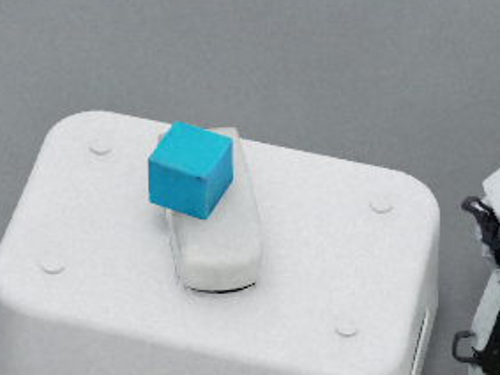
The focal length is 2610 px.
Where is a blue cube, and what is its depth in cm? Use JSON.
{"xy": [182, 172], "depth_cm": 156.2}
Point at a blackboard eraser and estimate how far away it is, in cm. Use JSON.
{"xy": [219, 264], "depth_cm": 156.5}
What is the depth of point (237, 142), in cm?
164.1
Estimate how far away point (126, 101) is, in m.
1.84
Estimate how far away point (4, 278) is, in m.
1.58
